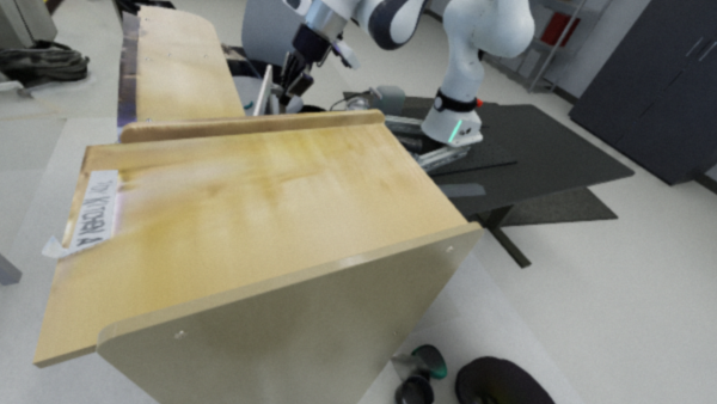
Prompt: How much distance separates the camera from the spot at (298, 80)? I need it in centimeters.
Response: Roughly 64.1 cm

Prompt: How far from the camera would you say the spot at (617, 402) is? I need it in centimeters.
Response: Roughly 125.2 cm

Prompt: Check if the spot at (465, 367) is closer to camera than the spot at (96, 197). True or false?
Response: False

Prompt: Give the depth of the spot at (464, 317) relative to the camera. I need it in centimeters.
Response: Roughly 140.8 cm

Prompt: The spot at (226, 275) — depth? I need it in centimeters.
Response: Roughly 27.9 cm

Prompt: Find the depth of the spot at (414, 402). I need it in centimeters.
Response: Roughly 111.7 cm

